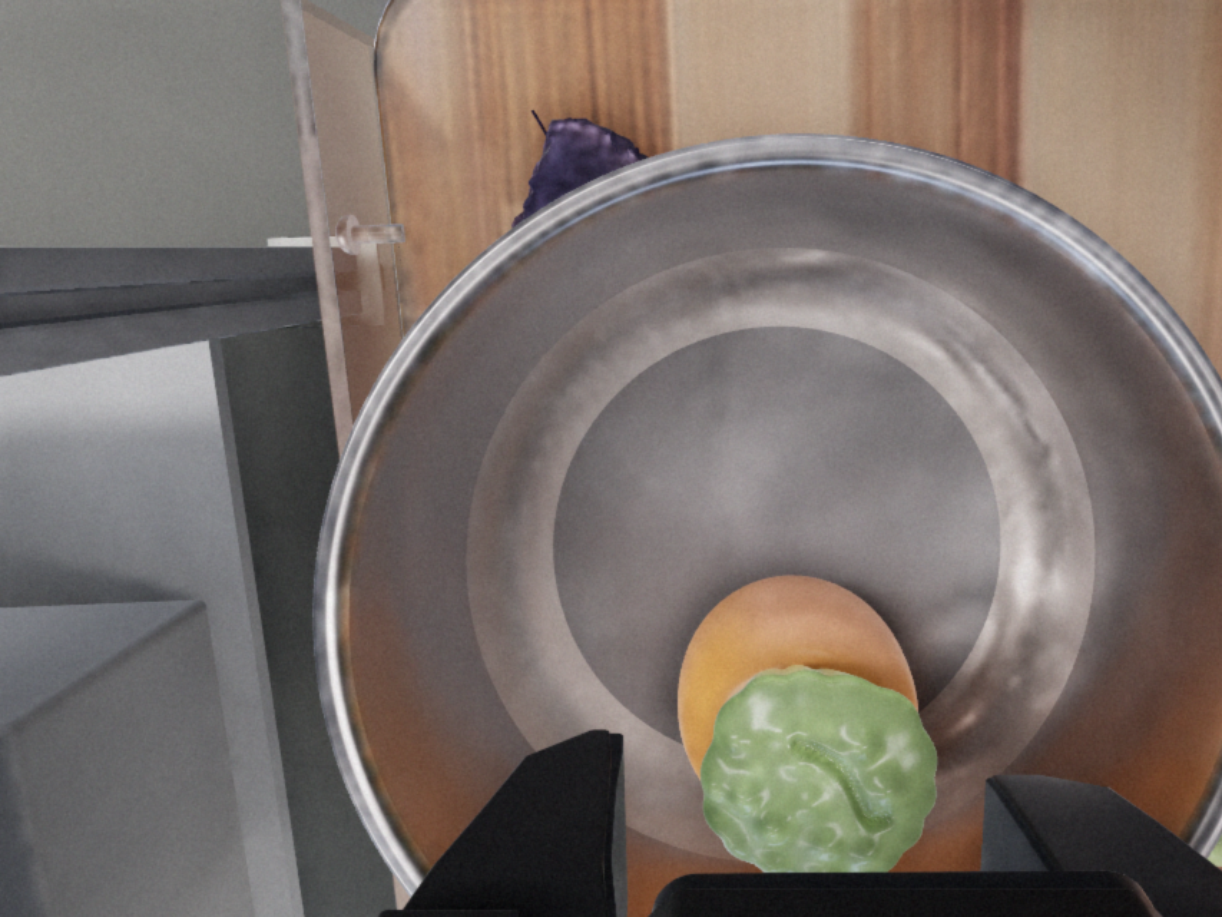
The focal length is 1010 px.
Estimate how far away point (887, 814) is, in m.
0.13
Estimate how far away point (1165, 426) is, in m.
0.13
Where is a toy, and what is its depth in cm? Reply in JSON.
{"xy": [824, 765], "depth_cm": 13.0}
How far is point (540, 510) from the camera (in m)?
0.17
